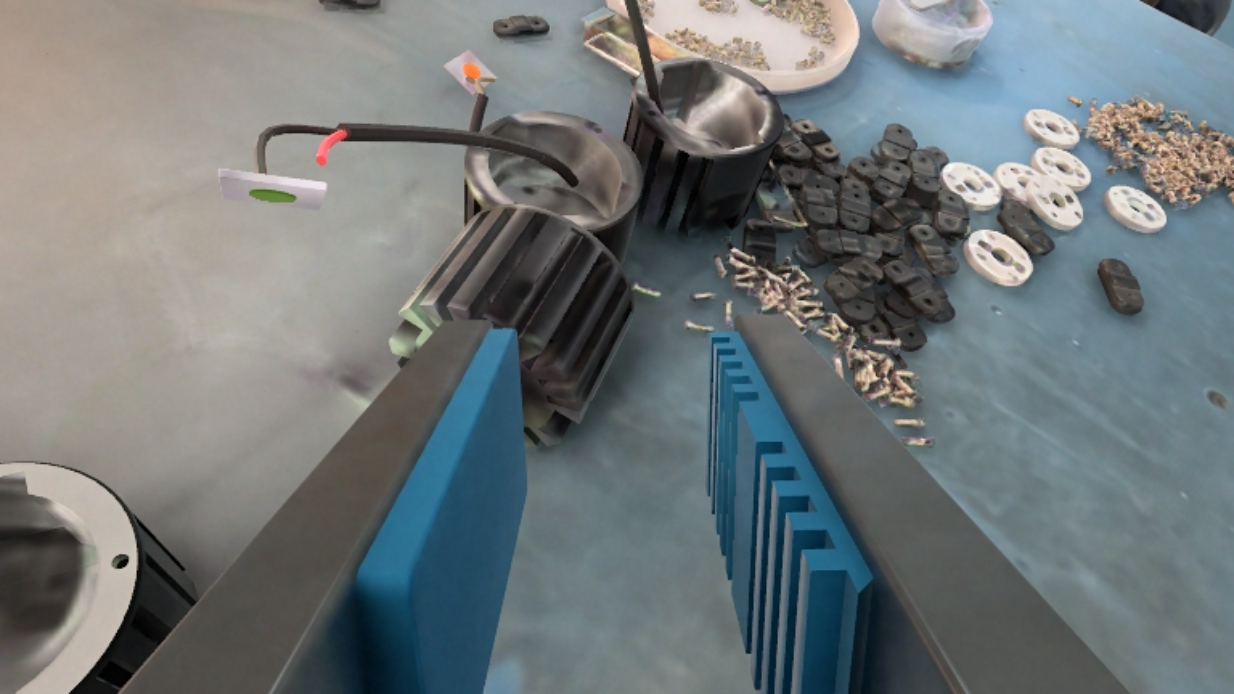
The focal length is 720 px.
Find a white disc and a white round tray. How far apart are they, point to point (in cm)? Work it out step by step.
White disc: pixel (993, 241), depth ≈ 27.3 cm
White round tray: pixel (669, 13), depth ≈ 32.8 cm
Difference in the image plane ≈ 16.3 cm
Depth difference = 32.8 − 27.3 = 5.5 cm
Total distance = √(difference in the image plane² + depth difference²) = √(16.3² + 5.5²) = 17.2 cm
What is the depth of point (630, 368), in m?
0.213
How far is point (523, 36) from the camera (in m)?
0.298
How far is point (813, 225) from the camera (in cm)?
25.6
